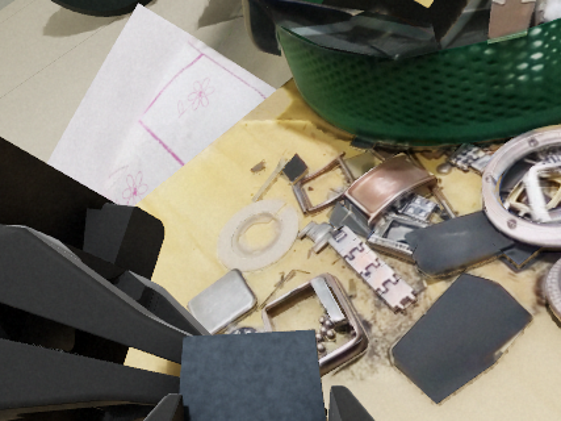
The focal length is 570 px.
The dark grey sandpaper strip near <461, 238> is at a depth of 25.8 cm.
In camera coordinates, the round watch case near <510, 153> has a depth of 27.2 cm.
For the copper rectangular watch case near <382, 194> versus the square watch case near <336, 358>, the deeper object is the copper rectangular watch case.
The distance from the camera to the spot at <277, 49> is 36.1 cm.
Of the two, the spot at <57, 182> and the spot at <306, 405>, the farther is the spot at <57, 182>.
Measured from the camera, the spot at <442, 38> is 29.6 cm away.
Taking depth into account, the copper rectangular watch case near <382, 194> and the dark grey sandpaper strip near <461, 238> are 4.6 cm apart.
